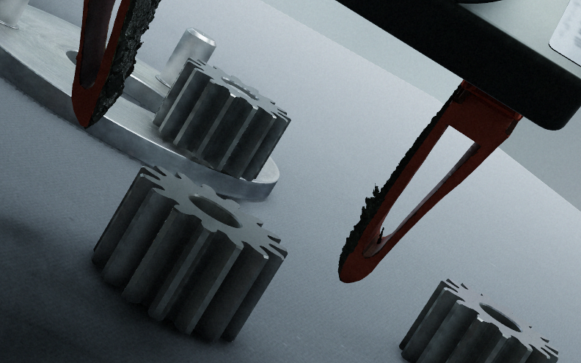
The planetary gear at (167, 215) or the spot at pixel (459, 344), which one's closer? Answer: the planetary gear at (167, 215)
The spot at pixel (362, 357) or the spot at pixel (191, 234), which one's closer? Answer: the spot at pixel (191, 234)
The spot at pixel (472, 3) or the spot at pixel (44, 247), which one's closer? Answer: the spot at pixel (472, 3)
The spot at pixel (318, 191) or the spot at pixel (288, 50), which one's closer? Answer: the spot at pixel (318, 191)
